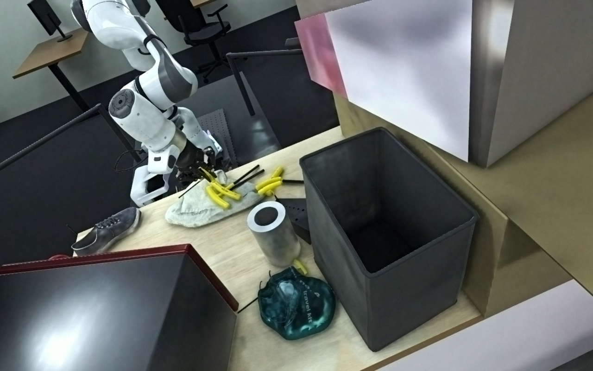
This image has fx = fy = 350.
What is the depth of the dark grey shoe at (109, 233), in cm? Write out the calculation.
True size: about 8.5 cm
Opposite edges: (100, 222), (116, 242)
Size in the image = sqrt((116 - 100)^2 + (242 - 222)^2) = 26 px
Depth = focal length * true size / size in the image = 350 * 8.5 / 26 = 114.4 cm
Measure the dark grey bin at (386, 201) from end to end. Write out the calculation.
True size: about 41.2 cm
Opposite edges: (337, 142), (442, 311)
Size in the image = sqrt((442 - 337)^2 + (311 - 142)^2) = 199 px
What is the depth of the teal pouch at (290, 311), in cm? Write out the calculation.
True size: about 14.7 cm
Opposite edges: (279, 334), (308, 276)
Size in the image = sqrt((308 - 279)^2 + (334 - 276)^2) = 65 px
Depth = focal length * true size / size in the image = 350 * 14.7 / 65 = 79.2 cm
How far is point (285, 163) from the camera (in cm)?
123.9
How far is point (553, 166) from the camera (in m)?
0.532
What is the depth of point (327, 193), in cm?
82.0
